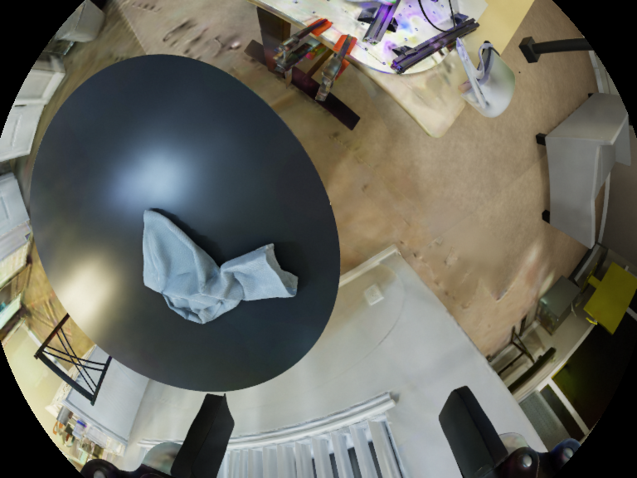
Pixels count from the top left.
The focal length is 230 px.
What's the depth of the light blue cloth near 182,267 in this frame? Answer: 0.446 metres
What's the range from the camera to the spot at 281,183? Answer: 0.424 metres
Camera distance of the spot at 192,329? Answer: 0.542 metres
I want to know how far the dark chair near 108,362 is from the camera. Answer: 0.804 metres
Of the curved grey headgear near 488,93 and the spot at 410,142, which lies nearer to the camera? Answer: The curved grey headgear near 488,93
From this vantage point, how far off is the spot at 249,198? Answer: 0.427 metres
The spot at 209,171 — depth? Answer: 0.395 metres
